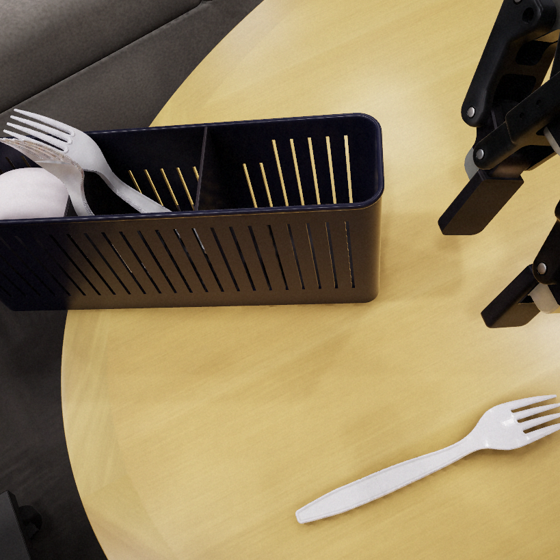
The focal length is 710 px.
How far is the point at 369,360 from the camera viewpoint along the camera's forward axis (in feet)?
1.391

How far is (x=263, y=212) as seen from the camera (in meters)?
0.350

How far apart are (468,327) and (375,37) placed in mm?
260

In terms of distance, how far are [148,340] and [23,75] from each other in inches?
22.25

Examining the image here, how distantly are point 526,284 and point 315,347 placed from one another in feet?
0.591

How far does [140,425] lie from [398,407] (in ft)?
0.501

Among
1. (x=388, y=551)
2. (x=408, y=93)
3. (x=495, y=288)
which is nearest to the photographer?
(x=388, y=551)

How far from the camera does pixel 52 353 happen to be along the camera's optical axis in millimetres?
1087

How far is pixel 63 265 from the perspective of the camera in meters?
0.411

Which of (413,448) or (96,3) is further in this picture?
(96,3)

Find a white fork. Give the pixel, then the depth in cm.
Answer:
[501, 418], 38.3 cm

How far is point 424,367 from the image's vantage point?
41.7 centimetres

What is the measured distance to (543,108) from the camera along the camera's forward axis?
251 mm

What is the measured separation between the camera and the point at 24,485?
0.990 metres

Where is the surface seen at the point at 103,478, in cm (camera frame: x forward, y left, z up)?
(40.9, 10.2, -11.5)

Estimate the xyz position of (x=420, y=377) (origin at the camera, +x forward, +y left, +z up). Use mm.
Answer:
(415, -81, -56)

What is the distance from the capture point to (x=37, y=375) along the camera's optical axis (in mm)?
1072
